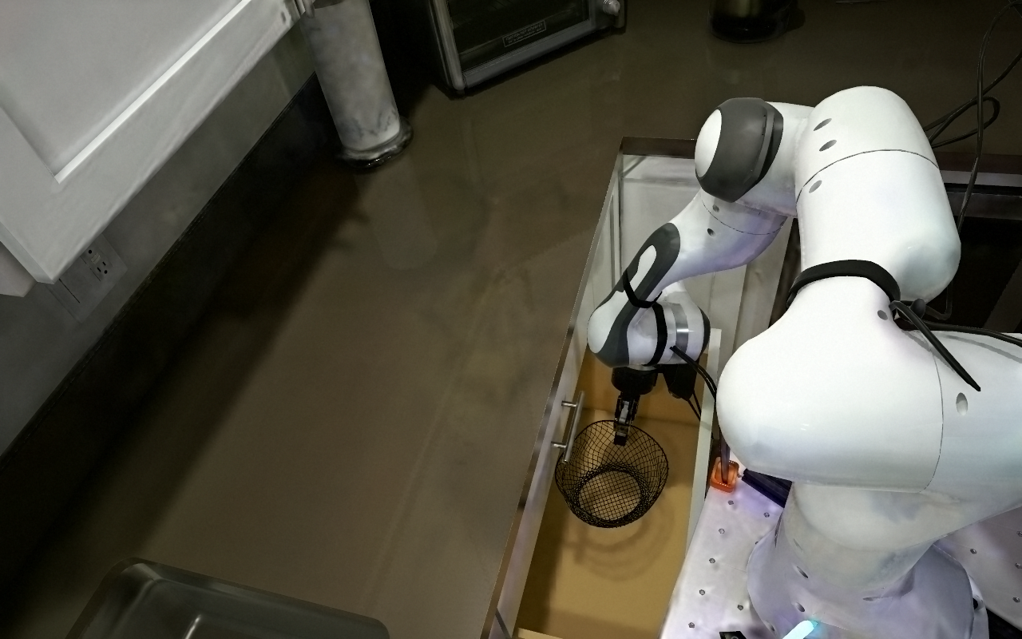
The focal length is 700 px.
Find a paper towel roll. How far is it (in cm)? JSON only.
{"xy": [356, 71], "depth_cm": 125.8}
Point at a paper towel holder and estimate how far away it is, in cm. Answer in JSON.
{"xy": [373, 161], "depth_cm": 136.7}
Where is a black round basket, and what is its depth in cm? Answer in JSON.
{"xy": [619, 523], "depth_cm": 111.5}
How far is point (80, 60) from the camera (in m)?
0.574
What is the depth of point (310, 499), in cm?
90.6
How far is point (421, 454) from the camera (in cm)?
92.9
